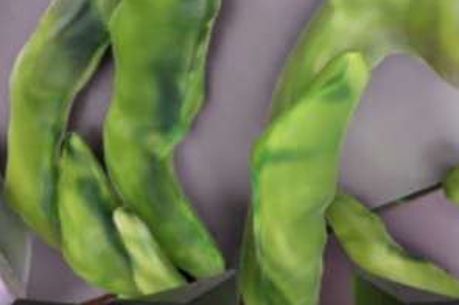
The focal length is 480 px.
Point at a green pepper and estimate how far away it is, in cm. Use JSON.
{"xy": [291, 143], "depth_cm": 17.3}
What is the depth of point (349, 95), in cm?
15.8
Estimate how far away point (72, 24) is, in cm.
17.7
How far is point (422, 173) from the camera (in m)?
0.257
